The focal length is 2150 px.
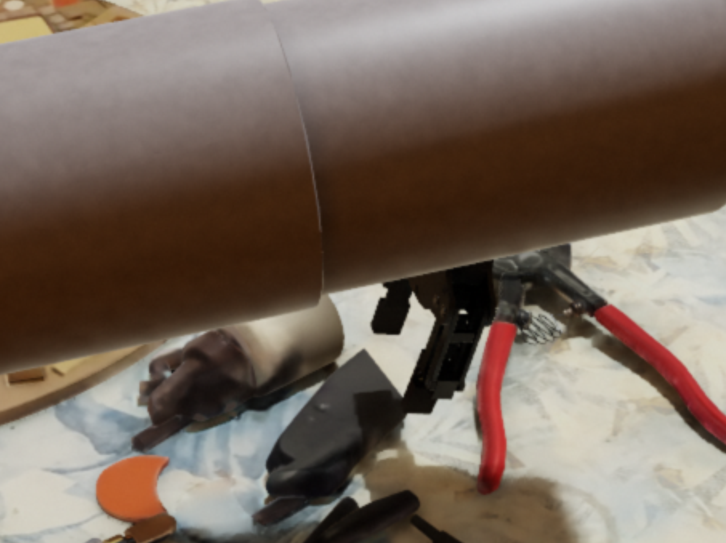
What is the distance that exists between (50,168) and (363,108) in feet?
0.277

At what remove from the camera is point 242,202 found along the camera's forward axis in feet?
1.861

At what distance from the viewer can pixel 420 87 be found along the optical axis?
57.8 cm

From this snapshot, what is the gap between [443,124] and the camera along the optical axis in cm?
57.9

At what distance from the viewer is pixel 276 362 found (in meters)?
1.172

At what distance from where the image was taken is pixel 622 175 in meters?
0.597

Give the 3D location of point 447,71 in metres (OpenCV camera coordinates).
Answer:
(0.023, -0.053, 0.580)

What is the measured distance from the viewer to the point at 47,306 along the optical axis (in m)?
0.566

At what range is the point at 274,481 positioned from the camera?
1.112 m

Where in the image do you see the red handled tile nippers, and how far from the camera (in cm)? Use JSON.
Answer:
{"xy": [563, 279], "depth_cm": 124.1}

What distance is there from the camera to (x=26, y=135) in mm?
558

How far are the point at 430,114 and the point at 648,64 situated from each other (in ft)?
0.202

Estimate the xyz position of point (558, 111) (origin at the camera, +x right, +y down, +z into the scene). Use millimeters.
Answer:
(52, -43, 585)

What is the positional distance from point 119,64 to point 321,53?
0.054m
